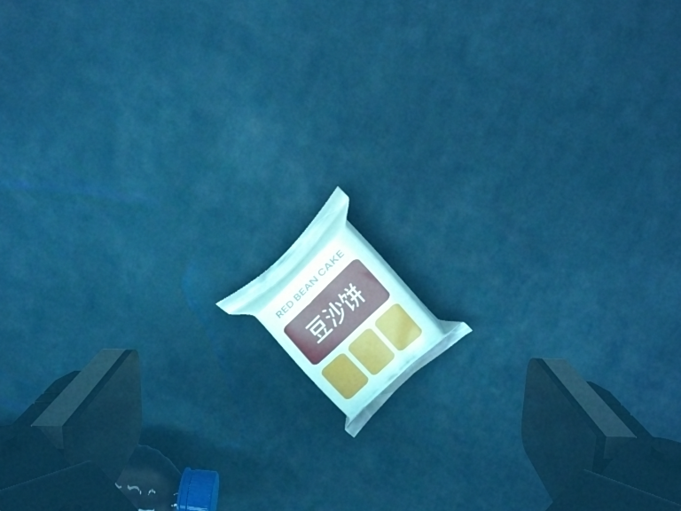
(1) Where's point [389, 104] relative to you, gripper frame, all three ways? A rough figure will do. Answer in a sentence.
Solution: Measured from the fingertips in the gripper frame, point [389, 104] lies 3 centimeters right, 6 centimeters up and 22 centimeters forward.
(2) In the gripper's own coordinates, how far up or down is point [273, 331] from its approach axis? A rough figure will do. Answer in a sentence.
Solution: In gripper coordinates, the vertical correction needed to align with point [273, 331] is 6 centimeters down.
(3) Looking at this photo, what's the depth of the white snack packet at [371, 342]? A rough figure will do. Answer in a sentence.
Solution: From the viewpoint of this photo, the white snack packet at [371, 342] is 35 centimeters away.
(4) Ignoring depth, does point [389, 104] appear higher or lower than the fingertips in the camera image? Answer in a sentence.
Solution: In the camera image, point [389, 104] appears higher than the fingertips.
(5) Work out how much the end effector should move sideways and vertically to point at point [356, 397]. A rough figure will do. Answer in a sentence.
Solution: Along its own axes, the gripper should go toward point [356, 397] by 1 centimeter right and 10 centimeters down.
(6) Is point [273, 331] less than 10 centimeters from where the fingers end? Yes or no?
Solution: No
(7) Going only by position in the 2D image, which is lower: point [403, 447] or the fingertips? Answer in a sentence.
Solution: Point [403, 447] is lower in the 2D image.
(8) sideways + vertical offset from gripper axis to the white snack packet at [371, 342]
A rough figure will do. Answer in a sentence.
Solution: The alignment correction needed for the white snack packet at [371, 342] in gripper coordinates is 2 centimeters right and 6 centimeters down.
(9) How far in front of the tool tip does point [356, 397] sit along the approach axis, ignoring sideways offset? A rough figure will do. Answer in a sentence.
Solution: The approach-axis offset between the TCP and point [356, 397] is 20 centimeters.
